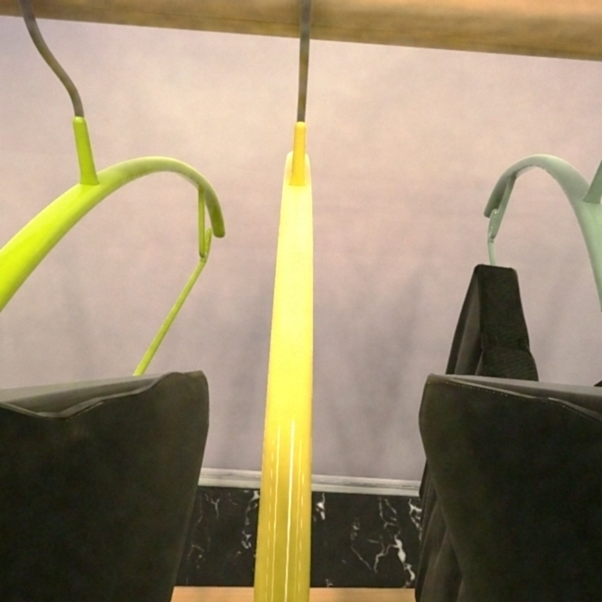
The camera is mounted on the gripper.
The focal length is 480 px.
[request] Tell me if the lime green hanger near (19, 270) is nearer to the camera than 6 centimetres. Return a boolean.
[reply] false
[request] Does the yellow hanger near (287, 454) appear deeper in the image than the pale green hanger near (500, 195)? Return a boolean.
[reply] false
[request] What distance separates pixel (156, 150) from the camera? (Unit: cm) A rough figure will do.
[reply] 51 centimetres.
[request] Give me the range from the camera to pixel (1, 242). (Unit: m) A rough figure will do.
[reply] About 0.56 metres.
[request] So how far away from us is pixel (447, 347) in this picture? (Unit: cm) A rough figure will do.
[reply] Around 63 centimetres.
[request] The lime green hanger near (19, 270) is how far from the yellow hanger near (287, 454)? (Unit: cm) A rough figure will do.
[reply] Close to 9 centimetres.
